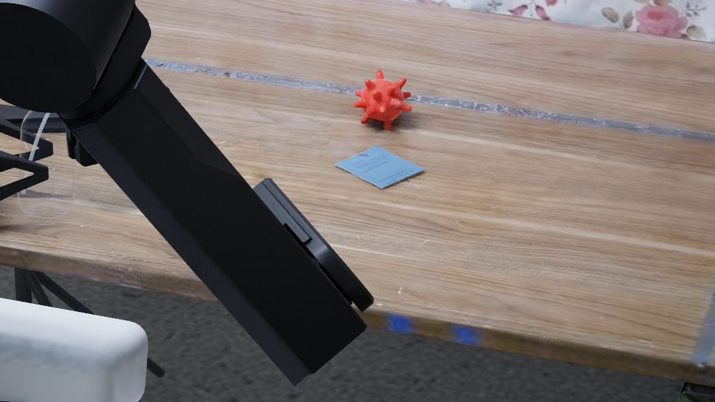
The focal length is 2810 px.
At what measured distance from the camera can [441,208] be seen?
9.928 ft

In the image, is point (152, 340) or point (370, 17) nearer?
point (370, 17)

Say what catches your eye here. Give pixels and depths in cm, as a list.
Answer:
- red spiky ball (380, 107): 316.4 cm
- light blue rectangle (363, 164): 310.7 cm

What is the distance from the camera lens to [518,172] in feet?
10.184

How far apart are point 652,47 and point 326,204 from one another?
569 mm

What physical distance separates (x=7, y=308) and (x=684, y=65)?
1.129m

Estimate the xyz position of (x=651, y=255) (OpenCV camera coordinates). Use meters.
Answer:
(0.308, 0.057, 2.941)

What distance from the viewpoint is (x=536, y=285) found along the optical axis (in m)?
2.882

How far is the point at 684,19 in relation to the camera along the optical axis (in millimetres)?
3420

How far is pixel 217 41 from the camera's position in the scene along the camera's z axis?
3397mm

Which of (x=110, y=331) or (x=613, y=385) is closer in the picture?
(x=110, y=331)

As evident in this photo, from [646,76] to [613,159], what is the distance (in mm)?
225

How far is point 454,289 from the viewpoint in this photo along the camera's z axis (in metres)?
2.871

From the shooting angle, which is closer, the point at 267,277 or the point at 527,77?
the point at 267,277

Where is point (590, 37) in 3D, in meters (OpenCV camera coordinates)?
(0.284, -0.199, 3.422)

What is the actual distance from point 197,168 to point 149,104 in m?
0.073

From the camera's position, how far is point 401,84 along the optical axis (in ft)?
10.466

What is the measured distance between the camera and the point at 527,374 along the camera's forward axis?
172.98 inches
